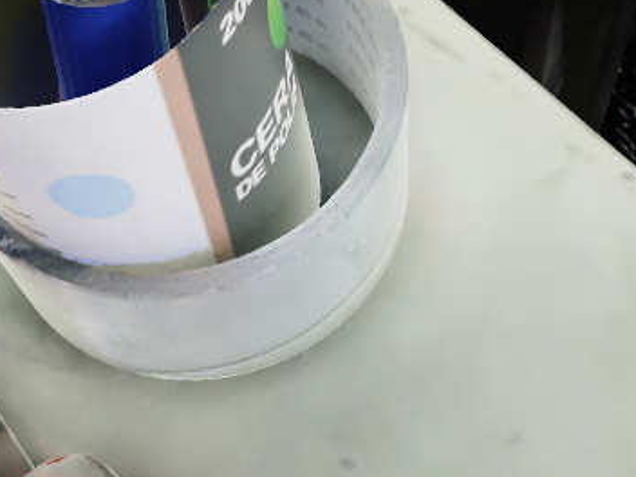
what depth is the clear tape roll seen at 326,9 at
Report lengths in mm. Reply in plain English.

It's 247 millimetres away.

Camera distance of pixel 611,418 in mm? Reply in plain English.

Roughly 233 millimetres from the viewpoint.

depth from camera for pixel 387,402
Report lengths in mm. Reply in plain English.

Looks like 237 millimetres.

how far between pixel 631,210 and the clear tape roll seen at 326,9
Report lengths in mm. Reply in plain English.

Around 78 millimetres, point to point.

Estimate how far from the lens pixel 631,210 is. Report lengths in mm. Reply in plain English.

251 millimetres.

Pixel 364,109 closer than 100 millimetres to the lens? Reply YES or NO.

NO.

At what distance from the camera does pixel 467,205 appear in mm? Reply in plain English.

Its depth is about 254 millimetres.

